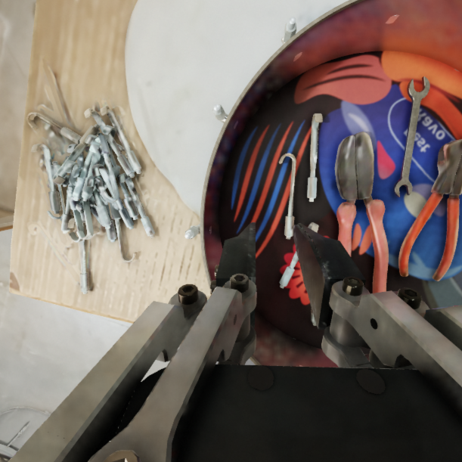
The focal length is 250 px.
L/R offset to the red handled pliers at (349, 187) from the tips?
Answer:
Probably 8 centimetres to the right.
Is the surface at (79, 184) sitting left or right of the fingertips?
Answer:
Left for the surface at (79, 184).
What's the approach-axis offset to the red handled pliers at (349, 187) from the fingertips?
Answer:
11 centimetres in the pointing direction.
